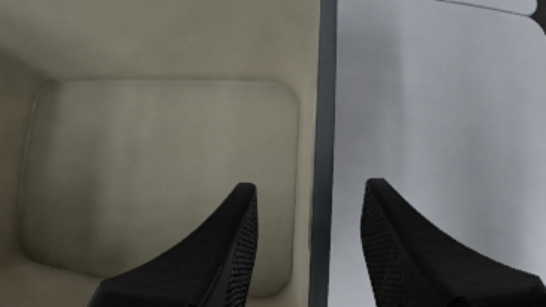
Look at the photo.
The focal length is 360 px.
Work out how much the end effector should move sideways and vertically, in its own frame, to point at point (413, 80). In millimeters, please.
right by 112, down by 28
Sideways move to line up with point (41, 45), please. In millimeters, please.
left by 252
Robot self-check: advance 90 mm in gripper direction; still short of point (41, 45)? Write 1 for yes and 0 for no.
1
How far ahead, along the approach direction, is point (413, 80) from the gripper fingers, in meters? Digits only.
0.253
